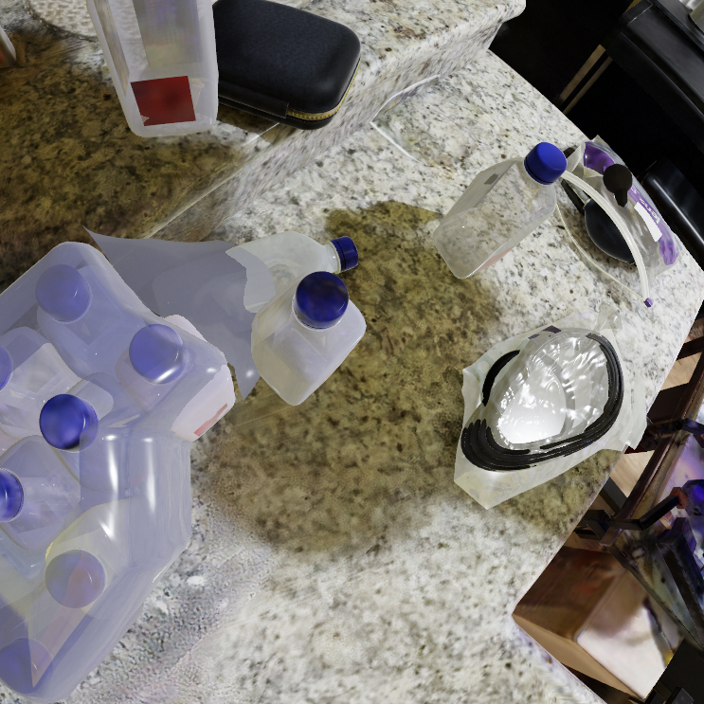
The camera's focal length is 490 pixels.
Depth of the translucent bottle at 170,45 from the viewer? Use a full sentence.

The depth of the translucent bottle at 170,45 is 20.9 cm.

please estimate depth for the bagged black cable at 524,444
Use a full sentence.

The depth of the bagged black cable at 524,444 is 42.9 cm.

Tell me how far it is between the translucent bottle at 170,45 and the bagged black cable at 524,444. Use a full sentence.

Taking depth into account, the translucent bottle at 170,45 and the bagged black cable at 524,444 are 41.7 cm apart.

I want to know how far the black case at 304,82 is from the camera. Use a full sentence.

In camera coordinates, the black case at 304,82 has a depth of 31.3 cm.

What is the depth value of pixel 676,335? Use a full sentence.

The camera sees pixel 676,335 at a depth of 54.7 cm.

